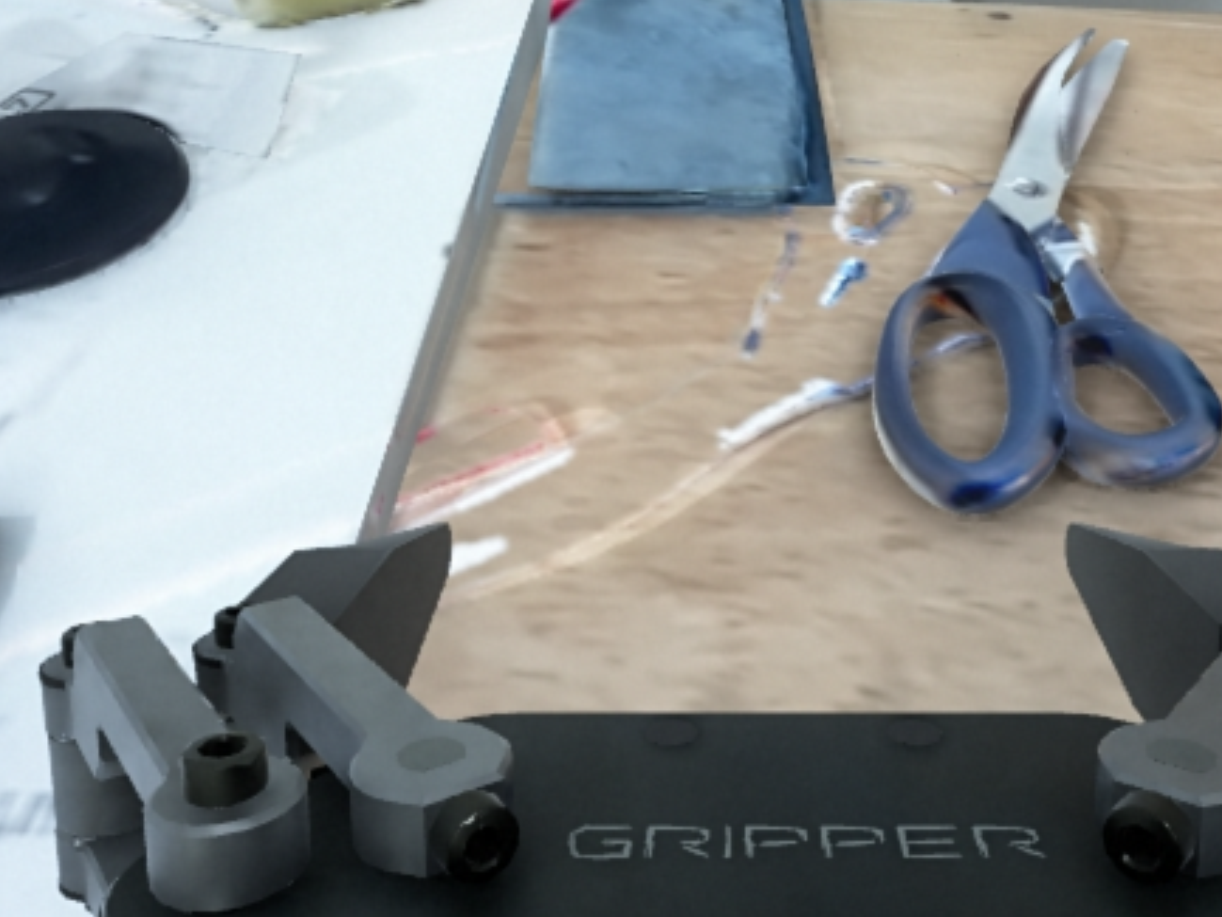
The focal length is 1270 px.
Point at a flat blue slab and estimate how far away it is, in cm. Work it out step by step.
Position in the image: (625, 117)
Edges: (542, 62), (818, 82)
Span in pixels = sqrt((818 - 542)**2 + (82 - 62)**2) = 277 px
Actual span ~ 9.0 cm
Depth = focal length * actual span / span in pixels = 1270 * 9.0 / 277 = 41.3 cm
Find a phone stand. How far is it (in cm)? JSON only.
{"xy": [26, 196], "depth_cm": 34.9}
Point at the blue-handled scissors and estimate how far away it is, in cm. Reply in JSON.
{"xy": [991, 275], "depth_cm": 32.6}
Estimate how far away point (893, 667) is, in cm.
25.1
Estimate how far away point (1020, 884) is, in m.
0.084
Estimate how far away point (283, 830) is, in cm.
8.2
